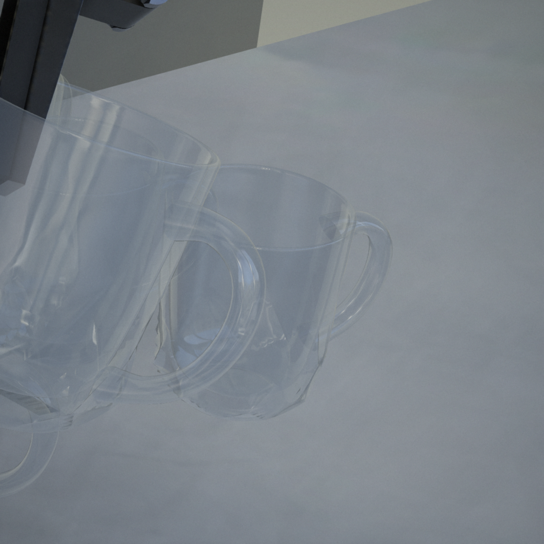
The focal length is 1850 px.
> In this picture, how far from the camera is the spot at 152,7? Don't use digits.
Five hundred six millimetres.
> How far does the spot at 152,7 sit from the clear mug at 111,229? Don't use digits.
Sixty-seven millimetres.
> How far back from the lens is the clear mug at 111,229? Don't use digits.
Four hundred seventy-nine millimetres.
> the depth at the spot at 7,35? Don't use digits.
Five hundred eight millimetres.
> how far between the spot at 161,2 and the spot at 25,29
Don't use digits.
Thirty-eight millimetres.
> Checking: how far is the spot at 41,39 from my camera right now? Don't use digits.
Four hundred ninety-five millimetres.
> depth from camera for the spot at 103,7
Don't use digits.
Five hundred thirteen millimetres.
